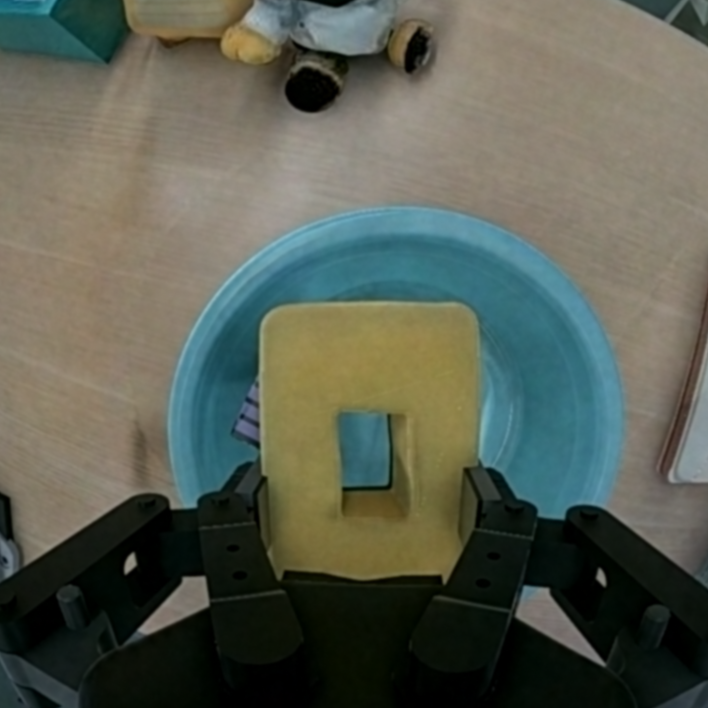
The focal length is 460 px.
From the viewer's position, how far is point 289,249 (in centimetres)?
20.5

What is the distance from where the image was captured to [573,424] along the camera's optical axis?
0.24 metres

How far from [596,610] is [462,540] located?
48mm

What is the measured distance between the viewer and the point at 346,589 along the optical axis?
7.8 centimetres

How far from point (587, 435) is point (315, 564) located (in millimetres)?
168

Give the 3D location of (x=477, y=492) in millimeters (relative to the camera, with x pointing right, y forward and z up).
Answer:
(33, 117, -37)

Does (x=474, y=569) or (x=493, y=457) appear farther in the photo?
(x=493, y=457)

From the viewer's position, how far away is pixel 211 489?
23.5 cm

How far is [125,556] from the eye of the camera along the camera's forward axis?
0.281 feet

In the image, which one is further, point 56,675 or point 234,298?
point 234,298

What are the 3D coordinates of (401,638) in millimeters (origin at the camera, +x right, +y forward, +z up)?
(7, 64, -46)

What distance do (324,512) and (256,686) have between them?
3.19 inches

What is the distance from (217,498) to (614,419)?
0.20 meters

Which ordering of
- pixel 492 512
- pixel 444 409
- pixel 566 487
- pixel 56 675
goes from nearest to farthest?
pixel 56 675 < pixel 492 512 < pixel 444 409 < pixel 566 487

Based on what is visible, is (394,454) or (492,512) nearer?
(492,512)

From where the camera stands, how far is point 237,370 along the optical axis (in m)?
0.25

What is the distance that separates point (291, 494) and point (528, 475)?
197 mm

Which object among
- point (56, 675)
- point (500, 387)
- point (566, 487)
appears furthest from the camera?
point (500, 387)

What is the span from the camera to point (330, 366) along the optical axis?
0.412 ft

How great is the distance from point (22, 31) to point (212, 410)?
1.061 feet

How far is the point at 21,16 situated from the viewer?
7.72 inches

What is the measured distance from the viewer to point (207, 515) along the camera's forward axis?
10.1cm

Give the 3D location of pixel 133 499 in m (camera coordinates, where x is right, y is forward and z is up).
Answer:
(-0.056, 0.104, -0.037)
